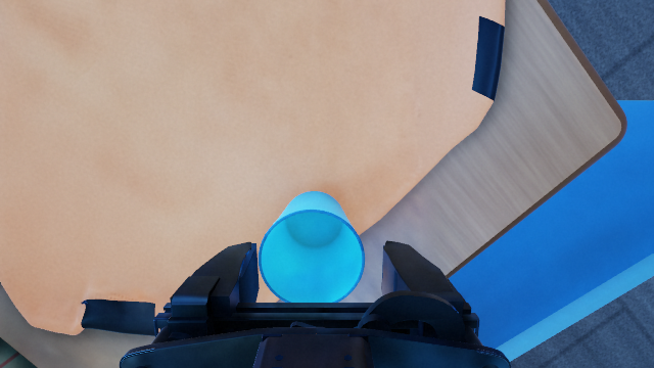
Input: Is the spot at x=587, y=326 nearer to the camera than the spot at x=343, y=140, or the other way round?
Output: spot at x=343, y=140
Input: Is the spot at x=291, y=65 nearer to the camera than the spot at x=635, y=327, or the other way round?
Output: spot at x=291, y=65
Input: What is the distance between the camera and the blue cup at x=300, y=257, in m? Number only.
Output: 0.191
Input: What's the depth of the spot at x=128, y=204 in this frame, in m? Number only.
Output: 0.199
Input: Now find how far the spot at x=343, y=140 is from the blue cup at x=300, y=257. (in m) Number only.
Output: 0.063
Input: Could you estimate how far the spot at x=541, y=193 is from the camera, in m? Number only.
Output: 0.203
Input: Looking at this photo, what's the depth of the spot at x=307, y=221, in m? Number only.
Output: 0.201
